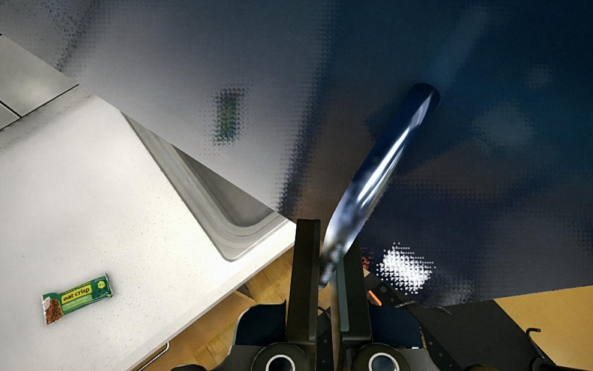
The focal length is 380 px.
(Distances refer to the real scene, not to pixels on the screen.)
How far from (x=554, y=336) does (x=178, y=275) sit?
5.023ft

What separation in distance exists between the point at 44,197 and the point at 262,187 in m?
0.834

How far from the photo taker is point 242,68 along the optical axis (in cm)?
9.7

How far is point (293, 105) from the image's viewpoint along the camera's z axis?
97mm

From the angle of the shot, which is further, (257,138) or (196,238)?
(196,238)

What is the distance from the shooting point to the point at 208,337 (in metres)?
1.325

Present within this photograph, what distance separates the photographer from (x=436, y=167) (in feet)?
0.269

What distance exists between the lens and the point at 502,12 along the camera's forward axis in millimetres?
46

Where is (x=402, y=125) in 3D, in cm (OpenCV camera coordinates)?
(1.7, -0.9, 6.0)

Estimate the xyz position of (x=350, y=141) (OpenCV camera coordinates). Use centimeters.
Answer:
(1.4, -1.1, 9.5)

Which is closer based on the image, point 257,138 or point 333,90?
point 333,90

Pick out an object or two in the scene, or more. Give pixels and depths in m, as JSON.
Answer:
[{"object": "green snack bar", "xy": [95, 292], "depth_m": 0.737}]

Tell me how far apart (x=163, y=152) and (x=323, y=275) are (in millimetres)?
818

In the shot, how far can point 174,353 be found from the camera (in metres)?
1.134

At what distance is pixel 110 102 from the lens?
0.778ft

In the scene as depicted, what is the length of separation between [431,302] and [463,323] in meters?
0.652

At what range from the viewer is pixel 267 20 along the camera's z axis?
7.4 cm

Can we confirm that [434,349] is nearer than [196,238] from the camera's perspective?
Yes
